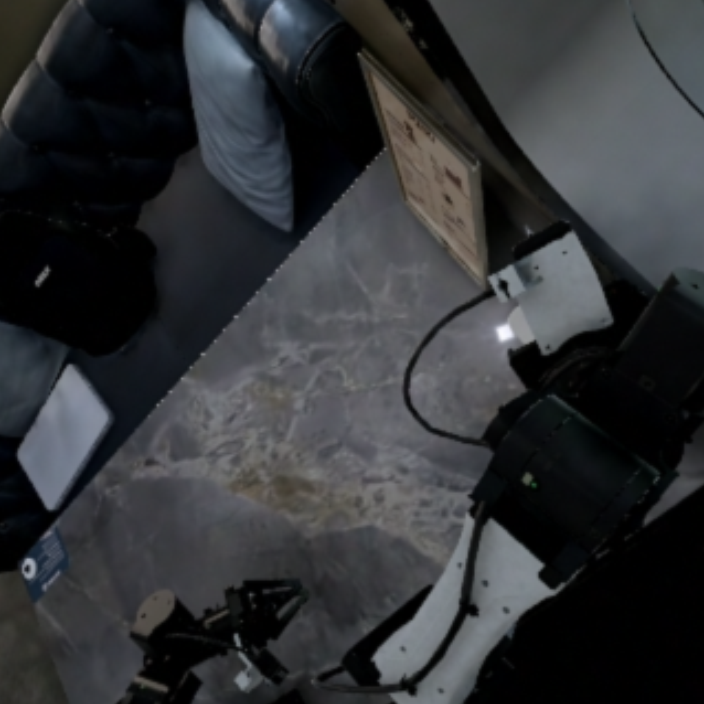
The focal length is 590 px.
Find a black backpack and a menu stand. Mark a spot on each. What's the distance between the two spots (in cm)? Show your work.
Black backpack: at (56, 290), depth ≈ 156.3 cm
Menu stand: at (429, 155), depth ≈ 71.9 cm
Gap across the image ≈ 89.4 cm
Depth gap = 156.3 − 71.9 = 84.4 cm
Total distance = √(gap across the image² + depth gap²) = √(89.4² + 84.4²) = 122.9 cm
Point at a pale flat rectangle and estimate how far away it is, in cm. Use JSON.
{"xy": [67, 433], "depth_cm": 177.8}
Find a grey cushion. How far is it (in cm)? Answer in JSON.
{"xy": [14, 367], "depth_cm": 172.1}
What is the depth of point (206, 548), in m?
1.111
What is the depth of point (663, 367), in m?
0.295
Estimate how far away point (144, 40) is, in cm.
141.1
